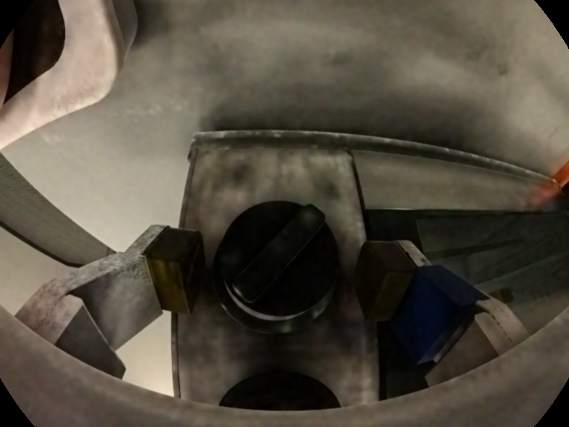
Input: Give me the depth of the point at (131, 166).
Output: 123 millimeters.
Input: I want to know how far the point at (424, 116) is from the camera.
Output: That's 99 millimeters.
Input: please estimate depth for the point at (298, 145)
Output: The camera is 98 millimeters from the point at (298, 145).
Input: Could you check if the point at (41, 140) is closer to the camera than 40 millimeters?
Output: No
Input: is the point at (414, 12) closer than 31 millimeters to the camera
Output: No
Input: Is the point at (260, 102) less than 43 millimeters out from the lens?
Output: No
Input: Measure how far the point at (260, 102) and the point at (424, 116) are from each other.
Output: It comes to 88 millimeters.
